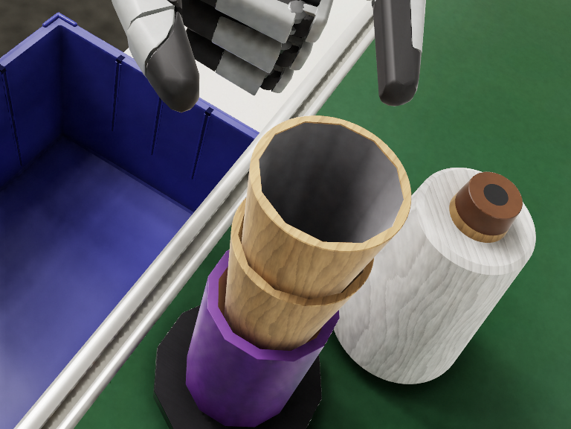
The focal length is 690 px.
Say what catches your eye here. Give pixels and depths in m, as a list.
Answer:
- hollow tapered cylinder [299,248]: 0.204 m

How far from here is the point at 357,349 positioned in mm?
357

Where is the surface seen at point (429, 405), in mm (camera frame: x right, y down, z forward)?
(77, 102, 372)

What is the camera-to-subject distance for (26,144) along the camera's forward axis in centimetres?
59.7

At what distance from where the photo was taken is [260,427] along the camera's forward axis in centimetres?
33.6

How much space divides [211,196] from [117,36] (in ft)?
4.87

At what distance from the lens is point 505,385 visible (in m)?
0.39

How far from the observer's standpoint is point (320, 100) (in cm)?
47.9

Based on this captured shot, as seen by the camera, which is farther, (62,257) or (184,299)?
(62,257)

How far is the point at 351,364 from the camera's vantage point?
37.5 centimetres

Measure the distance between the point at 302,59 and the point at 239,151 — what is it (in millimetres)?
249

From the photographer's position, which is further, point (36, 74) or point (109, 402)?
point (36, 74)

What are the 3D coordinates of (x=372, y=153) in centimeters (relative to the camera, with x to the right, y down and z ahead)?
(2.9, -2.0, 23.1)

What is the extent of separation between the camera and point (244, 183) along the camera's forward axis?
1.417ft

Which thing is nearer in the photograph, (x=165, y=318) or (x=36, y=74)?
(x=165, y=318)

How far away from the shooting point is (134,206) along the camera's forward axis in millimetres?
616

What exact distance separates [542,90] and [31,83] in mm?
403

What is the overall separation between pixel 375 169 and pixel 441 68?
0.32 m
